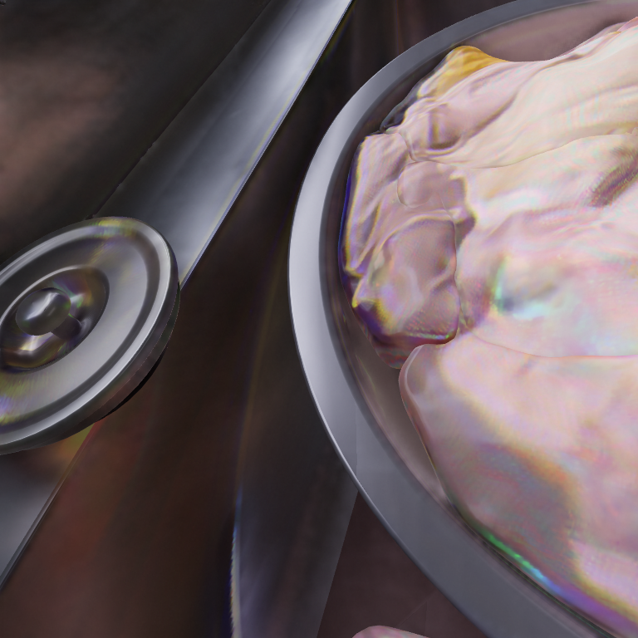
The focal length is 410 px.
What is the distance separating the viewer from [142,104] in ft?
0.696

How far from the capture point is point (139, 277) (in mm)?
128

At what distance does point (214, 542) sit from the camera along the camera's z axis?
18.8 cm

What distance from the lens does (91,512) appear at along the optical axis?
129 mm

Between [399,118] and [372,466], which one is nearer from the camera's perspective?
[372,466]

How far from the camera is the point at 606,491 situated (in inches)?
4.81

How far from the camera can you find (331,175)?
0.680 feet

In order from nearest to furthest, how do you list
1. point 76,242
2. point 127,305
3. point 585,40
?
point 127,305 → point 76,242 → point 585,40

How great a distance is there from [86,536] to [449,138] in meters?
0.229

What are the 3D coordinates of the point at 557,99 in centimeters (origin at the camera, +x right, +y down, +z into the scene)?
(10.5, -9.7, 17.9)

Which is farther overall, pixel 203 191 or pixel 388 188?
pixel 388 188

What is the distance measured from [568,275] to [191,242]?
14.2cm

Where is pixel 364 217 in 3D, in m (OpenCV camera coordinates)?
(0.023, -0.052, 0.208)

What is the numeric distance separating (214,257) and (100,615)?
0.431 ft

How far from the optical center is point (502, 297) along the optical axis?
0.530 feet

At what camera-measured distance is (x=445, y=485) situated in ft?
0.473

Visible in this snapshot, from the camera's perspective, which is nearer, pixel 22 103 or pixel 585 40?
pixel 22 103

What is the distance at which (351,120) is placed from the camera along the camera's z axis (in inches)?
8.83

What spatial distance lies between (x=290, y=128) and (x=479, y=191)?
9.6 centimetres

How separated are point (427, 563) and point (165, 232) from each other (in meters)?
0.155

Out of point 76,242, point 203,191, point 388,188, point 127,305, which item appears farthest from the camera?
point 388,188

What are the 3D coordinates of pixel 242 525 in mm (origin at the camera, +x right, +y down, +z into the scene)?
(-39, 105, 208)

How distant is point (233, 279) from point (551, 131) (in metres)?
0.150
